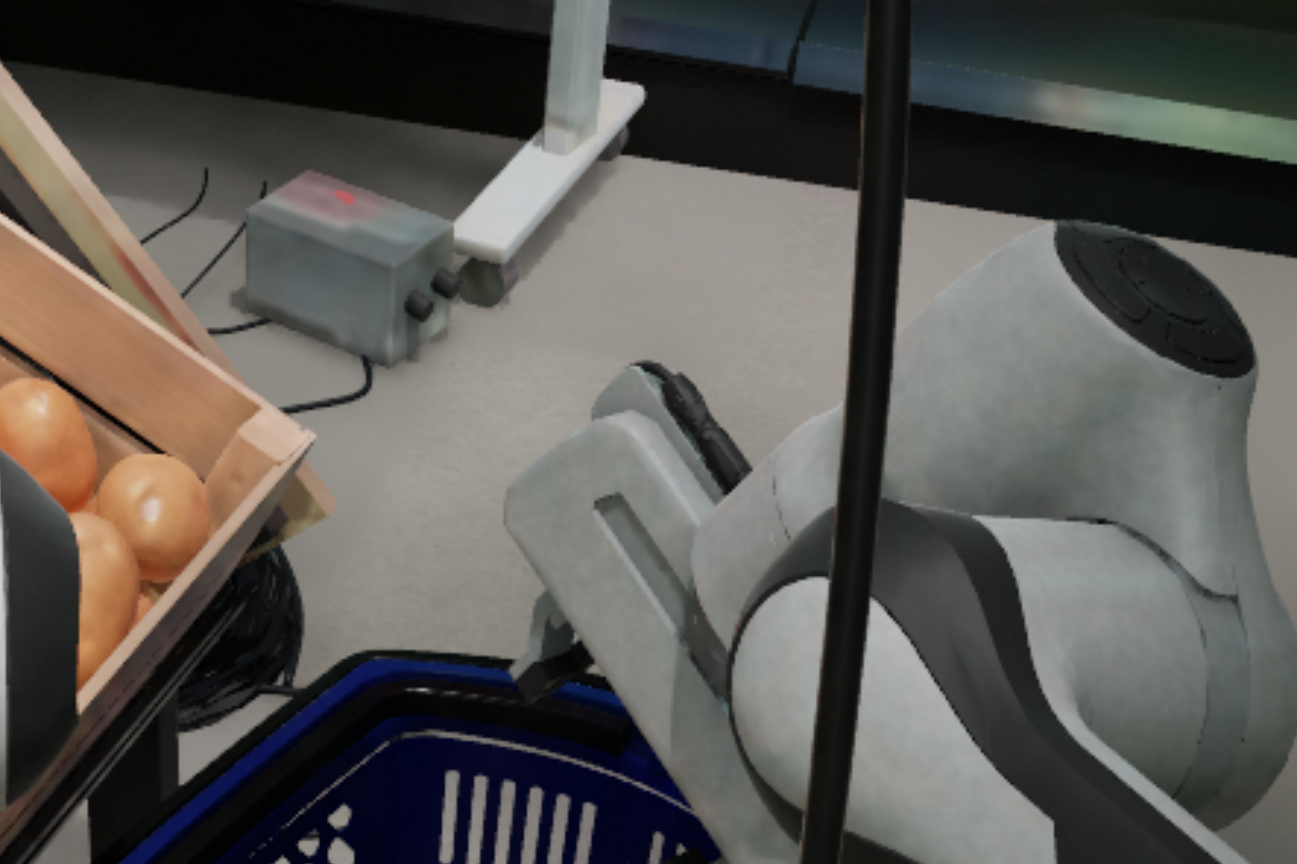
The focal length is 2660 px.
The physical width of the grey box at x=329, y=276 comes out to 0.2 meters.
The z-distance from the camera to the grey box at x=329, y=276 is 2.4 meters.
